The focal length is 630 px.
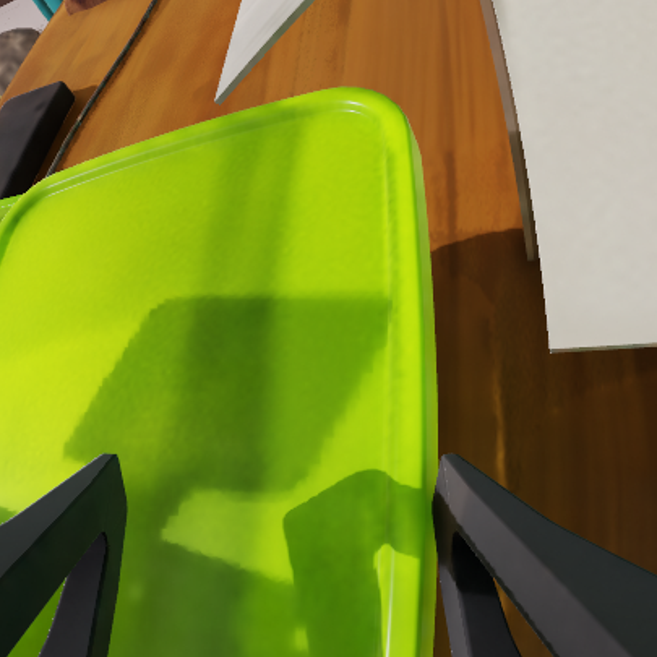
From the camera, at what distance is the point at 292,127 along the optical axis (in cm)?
18.0

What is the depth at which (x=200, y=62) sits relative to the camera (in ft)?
1.432

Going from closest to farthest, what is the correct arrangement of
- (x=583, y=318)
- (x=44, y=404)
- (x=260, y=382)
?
(x=583, y=318) → (x=260, y=382) → (x=44, y=404)

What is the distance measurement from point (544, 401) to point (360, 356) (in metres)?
0.134

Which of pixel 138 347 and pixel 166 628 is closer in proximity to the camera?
pixel 166 628

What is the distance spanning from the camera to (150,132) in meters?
0.413

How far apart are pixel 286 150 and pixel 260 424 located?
83 millimetres

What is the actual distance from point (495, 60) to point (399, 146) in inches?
2.10

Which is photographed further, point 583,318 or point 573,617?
point 583,318

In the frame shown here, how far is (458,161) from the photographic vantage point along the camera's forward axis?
0.312 metres

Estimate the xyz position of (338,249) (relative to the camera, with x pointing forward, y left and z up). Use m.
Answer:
(0.152, -0.002, 0.019)

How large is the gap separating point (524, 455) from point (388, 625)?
5.72 inches

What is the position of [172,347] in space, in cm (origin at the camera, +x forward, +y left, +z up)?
(15.6, 4.0, -0.5)

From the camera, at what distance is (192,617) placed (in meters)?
0.120

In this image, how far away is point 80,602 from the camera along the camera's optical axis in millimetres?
91

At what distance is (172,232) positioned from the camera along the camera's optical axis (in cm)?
17.7

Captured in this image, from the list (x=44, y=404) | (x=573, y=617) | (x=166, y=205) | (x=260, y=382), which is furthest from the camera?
(x=166, y=205)

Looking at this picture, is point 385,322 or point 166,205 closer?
point 385,322

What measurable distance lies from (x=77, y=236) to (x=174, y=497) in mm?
103

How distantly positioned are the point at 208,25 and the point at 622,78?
0.442m

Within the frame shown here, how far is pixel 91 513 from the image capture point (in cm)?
9.0

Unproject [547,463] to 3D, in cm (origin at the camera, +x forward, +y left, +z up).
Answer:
(22.9, -8.5, -5.2)

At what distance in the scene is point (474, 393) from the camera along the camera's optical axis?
0.829 feet
